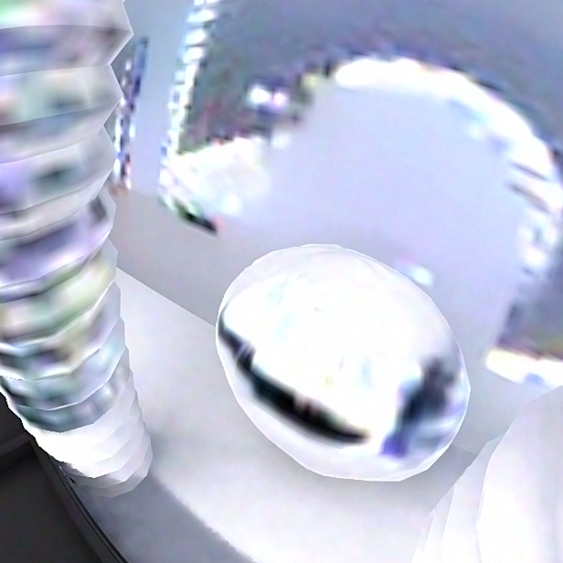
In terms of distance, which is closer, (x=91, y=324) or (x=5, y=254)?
(x=5, y=254)

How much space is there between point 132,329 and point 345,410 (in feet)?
1.007

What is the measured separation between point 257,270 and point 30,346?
0.411 ft

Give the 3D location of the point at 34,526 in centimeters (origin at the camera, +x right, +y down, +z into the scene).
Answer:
(-13.0, 12.1, 9.8)

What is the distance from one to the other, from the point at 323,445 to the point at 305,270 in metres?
0.088

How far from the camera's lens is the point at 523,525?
0.101 feet

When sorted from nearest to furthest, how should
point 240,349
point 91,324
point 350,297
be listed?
point 91,324 < point 350,297 < point 240,349

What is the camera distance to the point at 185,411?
25.7 cm

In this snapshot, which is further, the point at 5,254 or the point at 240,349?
the point at 240,349

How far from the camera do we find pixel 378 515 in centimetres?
17.4

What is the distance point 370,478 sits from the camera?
0.159 m

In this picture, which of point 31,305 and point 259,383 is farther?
point 259,383

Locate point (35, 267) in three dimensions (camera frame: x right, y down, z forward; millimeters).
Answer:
(-65, -4, 69)

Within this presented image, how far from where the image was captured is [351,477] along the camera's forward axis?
0.166 metres

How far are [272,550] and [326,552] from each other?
3.3 cm

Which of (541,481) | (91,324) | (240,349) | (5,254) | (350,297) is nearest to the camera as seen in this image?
(541,481)

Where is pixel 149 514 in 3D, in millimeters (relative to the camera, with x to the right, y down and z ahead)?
(-90, 151, 165)

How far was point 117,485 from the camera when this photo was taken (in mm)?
166

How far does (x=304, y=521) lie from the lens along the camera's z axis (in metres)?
0.171

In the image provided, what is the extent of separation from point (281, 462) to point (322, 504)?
0.151 feet

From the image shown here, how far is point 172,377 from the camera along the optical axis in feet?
0.966

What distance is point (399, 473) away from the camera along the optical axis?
0.156 metres

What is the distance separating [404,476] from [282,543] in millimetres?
87
